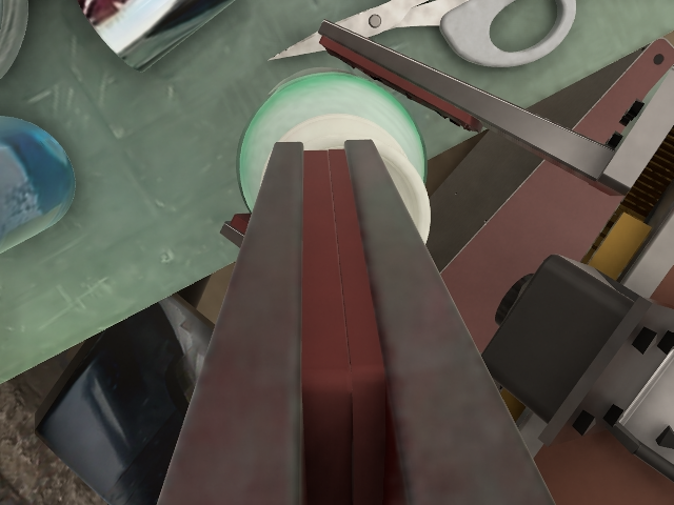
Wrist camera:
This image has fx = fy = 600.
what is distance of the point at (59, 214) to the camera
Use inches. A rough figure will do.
Estimated at 10 in.

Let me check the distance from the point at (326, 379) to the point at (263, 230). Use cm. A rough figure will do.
It comes to 2 cm.

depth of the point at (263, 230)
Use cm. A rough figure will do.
It's 5 cm away.

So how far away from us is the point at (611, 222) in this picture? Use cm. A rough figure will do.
It's 13 cm away.

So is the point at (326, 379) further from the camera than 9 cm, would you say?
No.

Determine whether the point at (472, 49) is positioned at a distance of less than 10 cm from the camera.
No.

